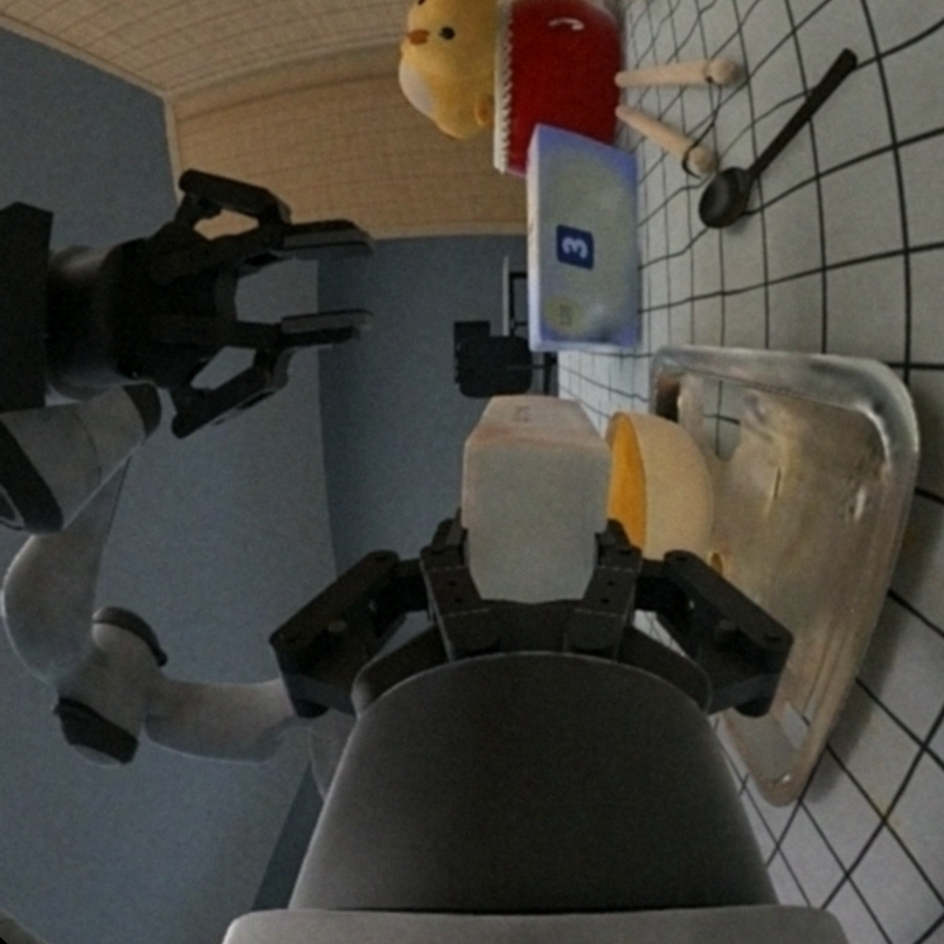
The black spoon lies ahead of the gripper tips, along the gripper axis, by 0.075 metres.
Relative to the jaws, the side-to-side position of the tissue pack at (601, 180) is 0.064 metres right.
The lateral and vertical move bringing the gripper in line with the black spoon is 0.106 metres right and 0.161 metres up.
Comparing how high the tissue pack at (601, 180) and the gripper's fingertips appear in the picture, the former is higher.
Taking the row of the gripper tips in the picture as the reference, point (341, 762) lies below it.
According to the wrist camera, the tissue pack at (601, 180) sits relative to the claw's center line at 0.209 metres up.
